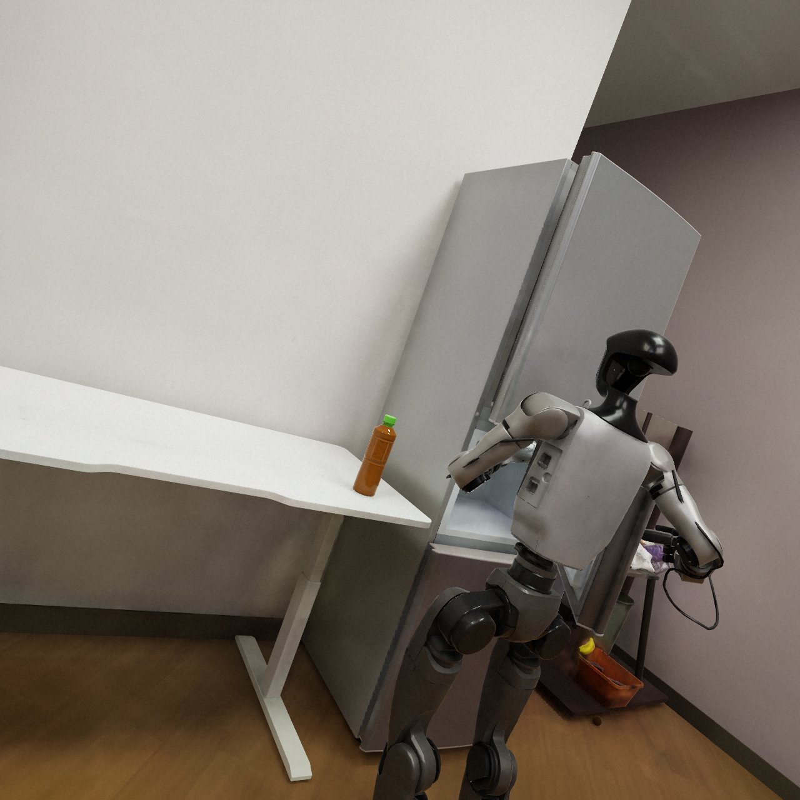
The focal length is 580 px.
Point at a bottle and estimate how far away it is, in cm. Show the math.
Position in the image: (367, 484)
Edges: (362, 494), (388, 423)
Size in the image = √((388 − 362)² + (494 − 423)²) = 76 px
Physical size ≈ 19.4 cm
Distance from the camera = focal length × physical size / size in the image = 580 × 19.4 / 76 = 148.1 cm
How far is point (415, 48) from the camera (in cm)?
176.5
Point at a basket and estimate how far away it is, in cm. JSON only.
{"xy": [609, 680], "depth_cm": 232.0}
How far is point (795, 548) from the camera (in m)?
2.426
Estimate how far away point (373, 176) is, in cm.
180.5
